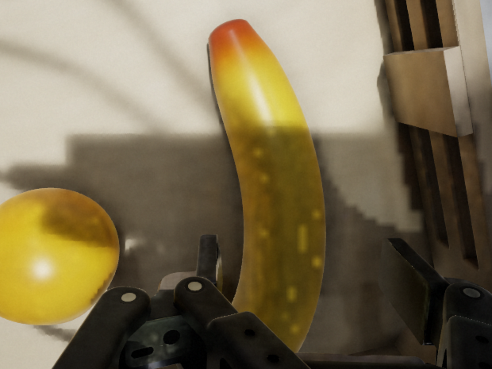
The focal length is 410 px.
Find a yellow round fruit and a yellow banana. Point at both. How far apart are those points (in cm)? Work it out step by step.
Yellow round fruit: at (65, 255), depth ≈ 15.3 cm
Yellow banana: at (266, 105), depth ≈ 15.8 cm
Gap across the image ≈ 9.5 cm
Depth gap = 15.8 − 15.3 = 0.5 cm
Total distance = √(gap across the image² + depth gap²) = √(9.5² + 0.5²) = 9.5 cm
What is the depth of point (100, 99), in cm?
18.9
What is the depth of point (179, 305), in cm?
11.4
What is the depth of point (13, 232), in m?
0.15
